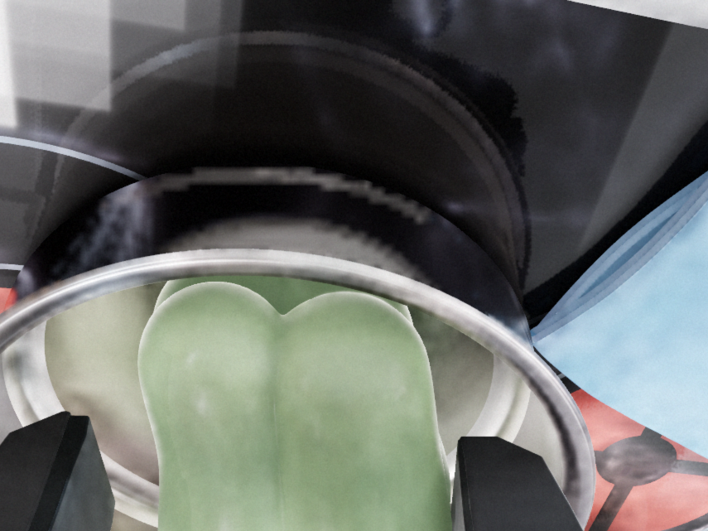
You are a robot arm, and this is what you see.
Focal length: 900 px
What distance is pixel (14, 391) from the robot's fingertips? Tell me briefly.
Around 52 mm, I'd say.

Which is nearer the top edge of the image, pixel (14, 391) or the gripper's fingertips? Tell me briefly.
Pixel (14, 391) is closer to the top edge than the gripper's fingertips.

